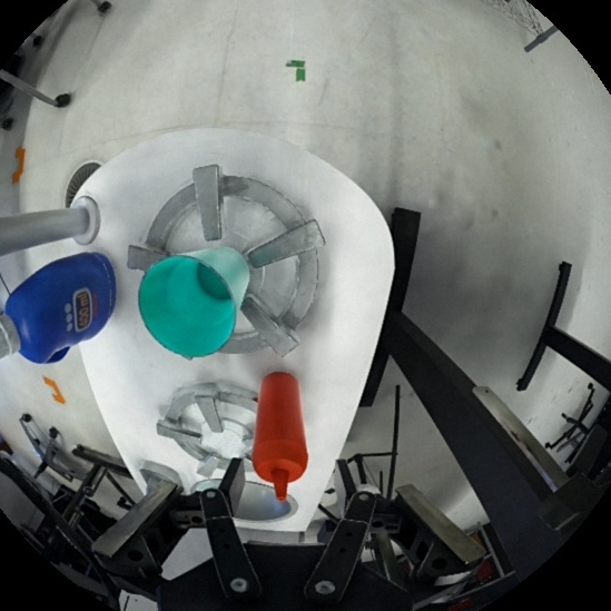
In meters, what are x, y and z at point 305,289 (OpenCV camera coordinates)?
(0.000, -0.011, 0.174)

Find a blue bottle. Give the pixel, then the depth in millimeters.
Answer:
[45,324], 97 millimeters

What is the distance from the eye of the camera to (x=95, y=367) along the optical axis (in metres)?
0.21

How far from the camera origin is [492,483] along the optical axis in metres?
0.20

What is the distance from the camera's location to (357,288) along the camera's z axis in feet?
0.62

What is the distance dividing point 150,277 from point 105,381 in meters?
0.21

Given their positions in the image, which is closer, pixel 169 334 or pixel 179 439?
pixel 169 334

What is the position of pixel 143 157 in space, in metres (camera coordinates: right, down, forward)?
(-0.125, -0.112, 0.143)

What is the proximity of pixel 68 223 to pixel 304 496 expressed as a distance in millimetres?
414

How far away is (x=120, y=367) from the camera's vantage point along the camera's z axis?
0.21 metres

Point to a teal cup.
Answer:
(203,317)

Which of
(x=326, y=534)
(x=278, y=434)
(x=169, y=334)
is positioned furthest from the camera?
(x=326, y=534)

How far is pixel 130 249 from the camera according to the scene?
0.468 feet

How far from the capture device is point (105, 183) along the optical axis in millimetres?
146

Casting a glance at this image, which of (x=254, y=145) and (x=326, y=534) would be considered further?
(x=326, y=534)

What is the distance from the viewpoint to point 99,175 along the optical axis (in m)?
0.14

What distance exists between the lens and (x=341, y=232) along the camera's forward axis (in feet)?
0.57

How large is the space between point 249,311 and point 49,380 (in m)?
1.41

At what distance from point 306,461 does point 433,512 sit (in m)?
0.08

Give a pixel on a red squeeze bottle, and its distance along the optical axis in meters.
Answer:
(278,413), 0.157 meters
